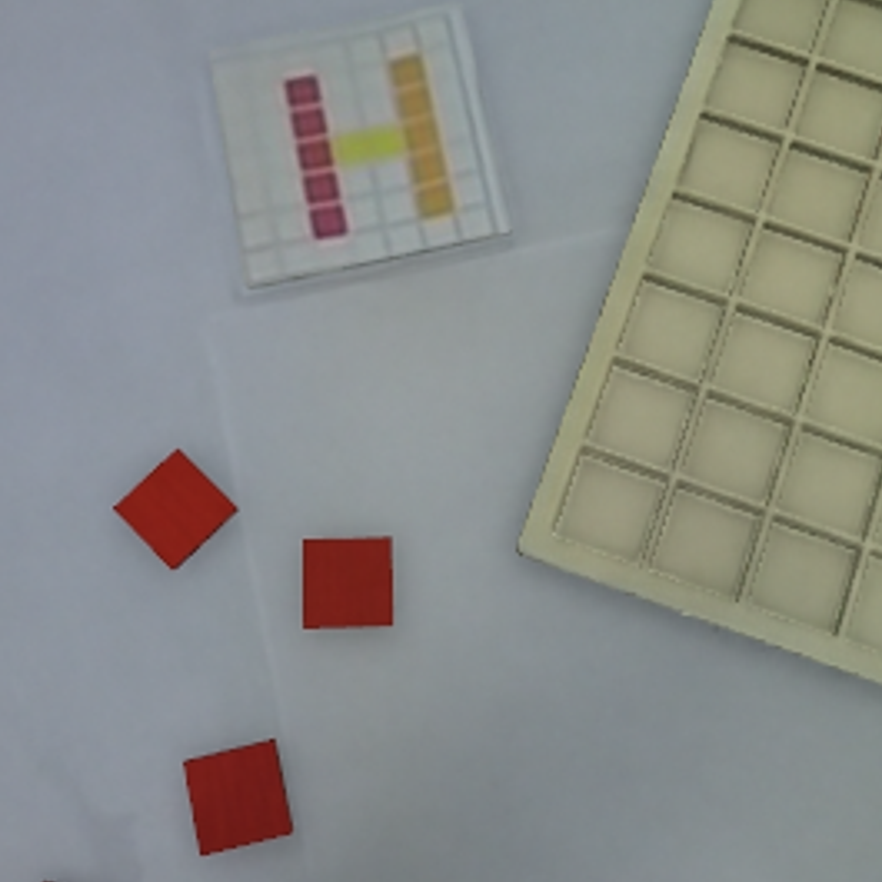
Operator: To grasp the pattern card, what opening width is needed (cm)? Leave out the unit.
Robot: 8.5
